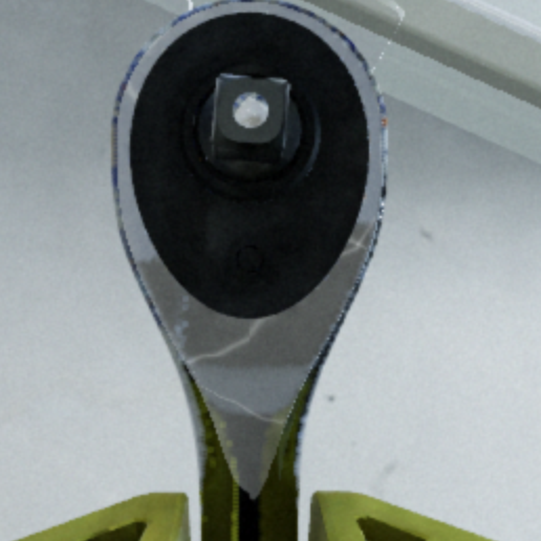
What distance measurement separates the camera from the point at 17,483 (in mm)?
216

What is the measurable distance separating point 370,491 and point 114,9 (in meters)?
0.128

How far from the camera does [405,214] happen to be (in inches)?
8.86

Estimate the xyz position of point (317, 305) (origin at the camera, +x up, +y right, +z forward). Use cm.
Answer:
(-0.3, 0.4, 8.8)

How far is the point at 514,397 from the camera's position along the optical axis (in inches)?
8.83

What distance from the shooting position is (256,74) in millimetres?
88

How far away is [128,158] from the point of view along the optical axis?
8.8 cm

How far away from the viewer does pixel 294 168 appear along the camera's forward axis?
0.288 feet

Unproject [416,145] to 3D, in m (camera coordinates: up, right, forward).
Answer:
(0.029, 0.034, 0.226)

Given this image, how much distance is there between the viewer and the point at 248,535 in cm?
9.0

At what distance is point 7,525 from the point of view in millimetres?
215

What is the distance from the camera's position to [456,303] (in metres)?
0.225

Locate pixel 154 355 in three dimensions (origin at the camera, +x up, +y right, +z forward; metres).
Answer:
(-0.020, -0.027, 0.219)

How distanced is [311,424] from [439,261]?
0.049 meters
